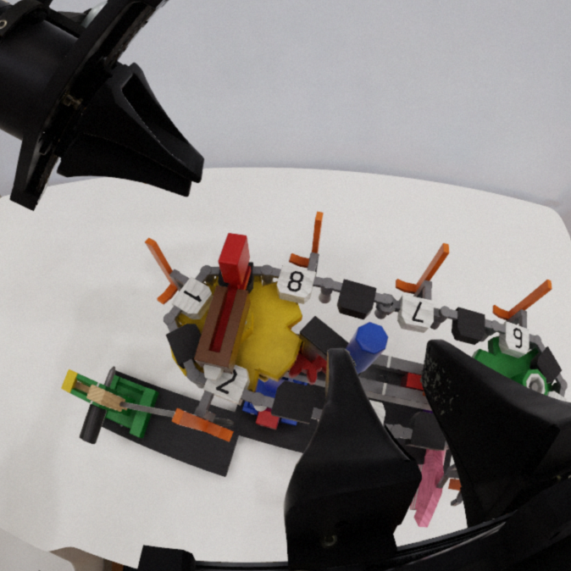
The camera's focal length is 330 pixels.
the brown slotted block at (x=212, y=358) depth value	16.3 centimetres
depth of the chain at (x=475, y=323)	19.0 centimetres
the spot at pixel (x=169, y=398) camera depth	31.9 centimetres
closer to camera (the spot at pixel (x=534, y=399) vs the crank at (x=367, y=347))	The spot at pixel (x=534, y=399)
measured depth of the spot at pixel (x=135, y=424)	29.4 centimetres
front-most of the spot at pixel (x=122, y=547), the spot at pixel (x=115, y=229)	The spot at pixel (x=122, y=547)
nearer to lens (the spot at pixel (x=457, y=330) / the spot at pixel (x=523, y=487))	The spot at pixel (x=523, y=487)
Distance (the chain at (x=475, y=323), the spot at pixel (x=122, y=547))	40.0 centimetres
